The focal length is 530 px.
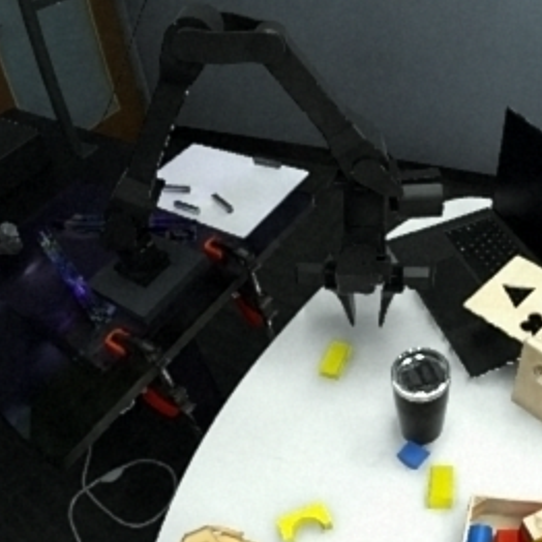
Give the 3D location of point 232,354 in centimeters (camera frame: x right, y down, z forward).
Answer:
(-13.0, 28.2, 177.4)

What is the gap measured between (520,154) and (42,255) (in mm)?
864

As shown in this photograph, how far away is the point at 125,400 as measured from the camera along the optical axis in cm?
66.9

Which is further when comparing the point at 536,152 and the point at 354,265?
the point at 536,152

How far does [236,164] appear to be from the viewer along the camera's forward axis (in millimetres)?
1007

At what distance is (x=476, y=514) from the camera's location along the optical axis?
57.0cm

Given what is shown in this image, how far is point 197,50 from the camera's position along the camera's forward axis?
0.514 meters

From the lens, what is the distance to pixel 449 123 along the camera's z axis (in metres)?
1.993

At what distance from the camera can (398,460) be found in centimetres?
67.3

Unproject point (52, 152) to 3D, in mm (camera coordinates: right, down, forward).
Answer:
(-548, -271, 1225)

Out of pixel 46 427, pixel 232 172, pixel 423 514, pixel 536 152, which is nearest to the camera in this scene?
pixel 423 514

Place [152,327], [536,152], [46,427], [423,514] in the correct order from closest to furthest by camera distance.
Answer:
[423,514], [46,427], [152,327], [536,152]

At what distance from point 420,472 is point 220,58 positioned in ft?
1.842

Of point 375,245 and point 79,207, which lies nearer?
point 375,245

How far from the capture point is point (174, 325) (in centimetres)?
74.1

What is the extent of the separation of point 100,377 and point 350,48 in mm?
1774

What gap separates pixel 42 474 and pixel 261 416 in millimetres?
1138

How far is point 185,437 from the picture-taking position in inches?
61.67

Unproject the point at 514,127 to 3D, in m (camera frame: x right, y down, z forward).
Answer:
(0.422, -0.242, 0.830)

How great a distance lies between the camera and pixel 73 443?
0.624 metres

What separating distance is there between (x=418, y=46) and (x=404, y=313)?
139.0 centimetres

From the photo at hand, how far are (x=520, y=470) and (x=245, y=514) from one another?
0.359 m

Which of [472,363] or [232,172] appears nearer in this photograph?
[472,363]
